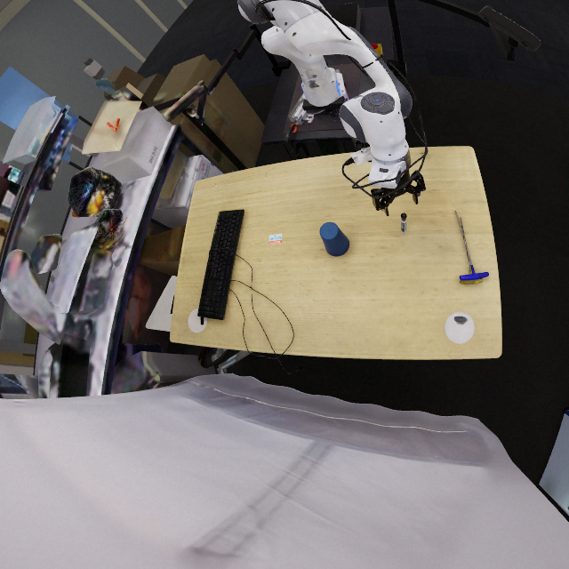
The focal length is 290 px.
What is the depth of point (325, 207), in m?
1.03
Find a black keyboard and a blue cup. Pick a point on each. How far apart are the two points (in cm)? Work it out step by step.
Black keyboard: at (221, 247), depth: about 113.2 cm
Blue cup: at (338, 239), depth: about 87.9 cm
Difference in the image plane: about 41.0 cm
Depth difference = 113.2 - 87.9 = 25.3 cm
Distance = sqrt(difference in the image plane^2 + depth difference^2) = sqrt(41.0^2 + 25.3^2) = 48.2 cm
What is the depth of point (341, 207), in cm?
100.6
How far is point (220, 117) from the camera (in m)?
1.65
